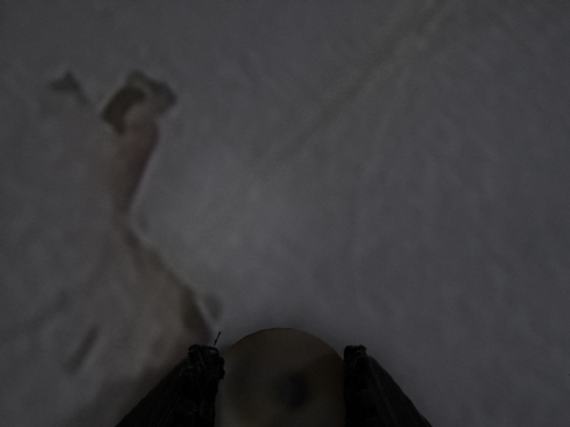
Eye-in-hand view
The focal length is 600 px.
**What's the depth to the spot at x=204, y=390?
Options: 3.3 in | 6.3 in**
3.3 in

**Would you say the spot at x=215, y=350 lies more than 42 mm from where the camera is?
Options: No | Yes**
Yes

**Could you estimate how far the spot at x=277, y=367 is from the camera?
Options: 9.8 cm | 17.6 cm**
9.8 cm

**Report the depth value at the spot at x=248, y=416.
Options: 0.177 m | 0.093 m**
0.093 m

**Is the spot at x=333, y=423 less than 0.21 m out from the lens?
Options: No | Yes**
Yes

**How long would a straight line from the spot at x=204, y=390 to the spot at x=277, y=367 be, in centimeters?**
1.7 cm.

